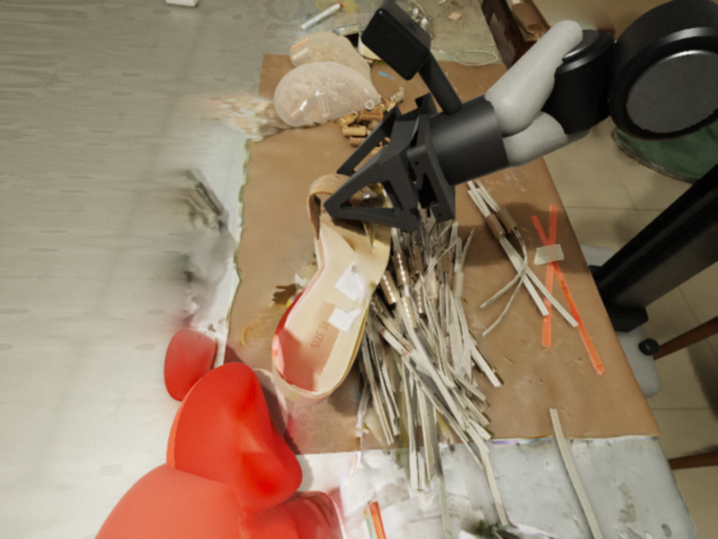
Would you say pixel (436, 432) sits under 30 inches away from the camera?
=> yes
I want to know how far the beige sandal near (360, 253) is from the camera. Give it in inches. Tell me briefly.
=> About 13.1 inches from the camera.
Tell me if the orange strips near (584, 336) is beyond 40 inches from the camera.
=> no
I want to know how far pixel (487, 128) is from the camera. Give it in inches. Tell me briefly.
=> Somewhere near 10.3 inches.
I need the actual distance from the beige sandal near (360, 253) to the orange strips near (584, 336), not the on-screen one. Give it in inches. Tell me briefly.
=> approx 12.1 inches
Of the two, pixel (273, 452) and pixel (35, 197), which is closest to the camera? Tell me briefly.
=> Pixel (273, 452), it seems.
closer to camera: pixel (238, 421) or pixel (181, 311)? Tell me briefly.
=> Pixel (238, 421), I think.
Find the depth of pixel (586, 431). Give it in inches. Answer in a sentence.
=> It's about 15.5 inches away.
